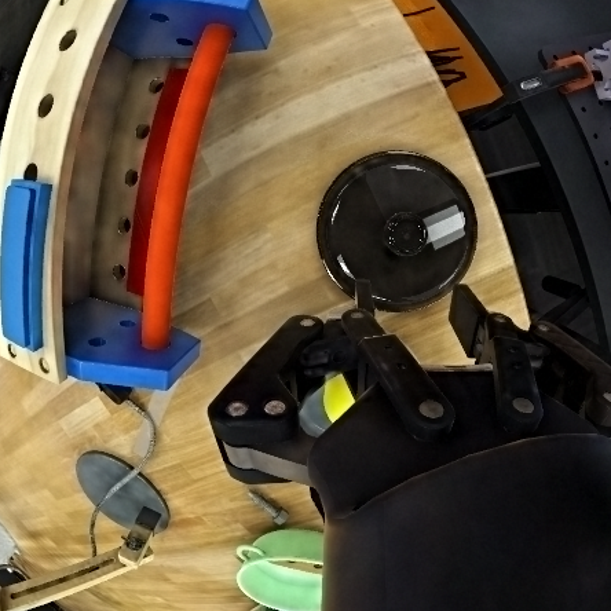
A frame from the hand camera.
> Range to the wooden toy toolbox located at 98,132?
8.8 in
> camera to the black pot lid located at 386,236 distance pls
8.5 in
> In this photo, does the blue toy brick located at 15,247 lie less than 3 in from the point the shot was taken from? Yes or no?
No
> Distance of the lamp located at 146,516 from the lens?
13.4 in
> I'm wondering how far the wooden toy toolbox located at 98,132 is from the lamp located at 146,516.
16.4 in
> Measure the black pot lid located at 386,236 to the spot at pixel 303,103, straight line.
4.9 in
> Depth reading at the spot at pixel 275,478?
3.5 in
